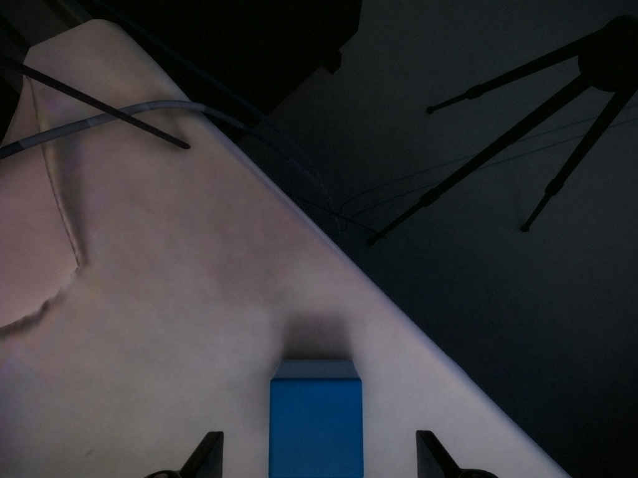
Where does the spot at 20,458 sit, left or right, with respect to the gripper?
left
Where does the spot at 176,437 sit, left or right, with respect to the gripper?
left
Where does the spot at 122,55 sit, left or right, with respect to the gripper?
left
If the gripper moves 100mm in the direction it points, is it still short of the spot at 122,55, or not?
No.
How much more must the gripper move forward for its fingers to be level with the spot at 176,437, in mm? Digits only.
65
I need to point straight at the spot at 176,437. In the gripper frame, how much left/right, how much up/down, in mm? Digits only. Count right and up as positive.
[-96, -27]
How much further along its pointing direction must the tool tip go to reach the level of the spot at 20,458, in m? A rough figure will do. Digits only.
0.05
